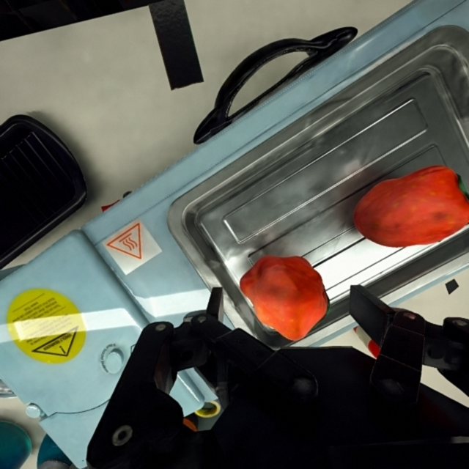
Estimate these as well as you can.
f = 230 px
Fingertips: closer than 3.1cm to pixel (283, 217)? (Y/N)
N
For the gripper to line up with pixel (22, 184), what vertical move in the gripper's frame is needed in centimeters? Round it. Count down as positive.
-8
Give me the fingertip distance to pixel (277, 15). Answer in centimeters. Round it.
38
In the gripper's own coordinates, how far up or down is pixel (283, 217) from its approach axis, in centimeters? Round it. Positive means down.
-5
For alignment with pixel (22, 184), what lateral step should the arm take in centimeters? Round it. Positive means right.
-38
